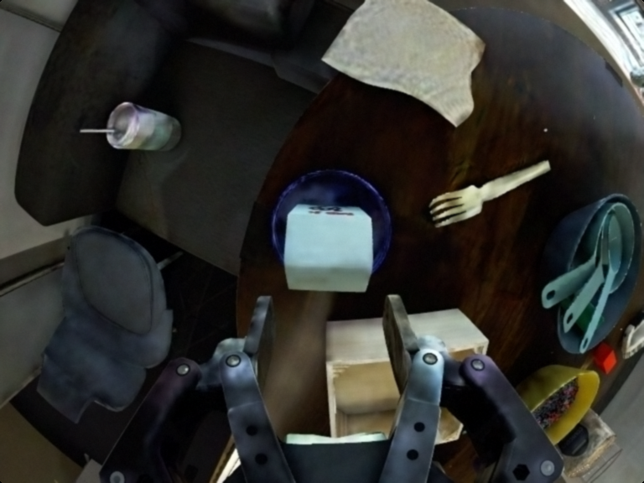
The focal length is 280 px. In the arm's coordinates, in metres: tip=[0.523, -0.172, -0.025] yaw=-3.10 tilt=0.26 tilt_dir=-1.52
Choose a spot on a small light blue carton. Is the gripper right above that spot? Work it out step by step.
Small light blue carton: at (325, 241)
Where the gripper would land: (328, 282)
Error right in the image ≈ -0.002 m
Error up in the image ≈ 0.027 m
Image right, in the arm's axes = (cos(yaw), sin(yaw)) = (cos(-3.10), sin(-3.10)) = (-0.999, -0.042)
Image up, in the arm's axes = (-sin(yaw), cos(yaw)) = (0.042, -0.999)
Move = error right × image right + error up × image up = -0.002 × (-0.999, -0.042) + 0.027 × (0.042, -0.999) = (0.003, -0.027) m
New position = tip + move = (0.523, -0.172) + (0.003, -0.027) = (0.526, -0.199) m
Distance to move = √(0.003² + (-0.027)²) = 0.027 m
Lined up (within 0.02 m)? 0.027 ≥ 0.02, so no
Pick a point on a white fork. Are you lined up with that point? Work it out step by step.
White fork: at (491, 189)
Where the gripper would land: (328, 282)
Error right in the image ≈ 0.150 m
Error up in the image ≈ 0.062 m
Image right, in the arm's axes = (cos(yaw), sin(yaw)) = (cos(-3.10), sin(-3.10)) = (-0.999, -0.042)
Image up, in the arm's axes = (-sin(yaw), cos(yaw)) = (0.042, -0.999)
Move = error right × image right + error up × image up = 0.150 × (-0.999, -0.042) + 0.062 × (0.042, -0.999) = (-0.147, -0.068) m
New position = tip + move = (0.523, -0.172) + (-0.147, -0.068) = (0.376, -0.240) m
Distance to move = √((-0.147)² + (-0.068)²) = 0.162 m
Lined up (within 0.02 m)? 0.162 ≥ 0.02, so no
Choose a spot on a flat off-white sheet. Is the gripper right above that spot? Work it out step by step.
Flat off-white sheet: at (437, 77)
Where the gripper would land: (328, 282)
Error right in the image ≈ 0.094 m
Error up in the image ≈ 0.156 m
Image right, in the arm's axes = (cos(yaw), sin(yaw)) = (cos(-3.10), sin(-3.10)) = (-0.999, -0.042)
Image up, in the arm's axes = (-sin(yaw), cos(yaw)) = (0.042, -0.999)
Move = error right × image right + error up × image up = 0.094 × (-0.999, -0.042) + 0.156 × (0.042, -0.999) = (-0.087, -0.160) m
New position = tip + move = (0.523, -0.172) + (-0.087, -0.160) = (0.436, -0.332) m
Distance to move = √((-0.087)² + (-0.160)²) = 0.182 m
Lined up (within 0.02 m)? 0.182 ≥ 0.02, so no
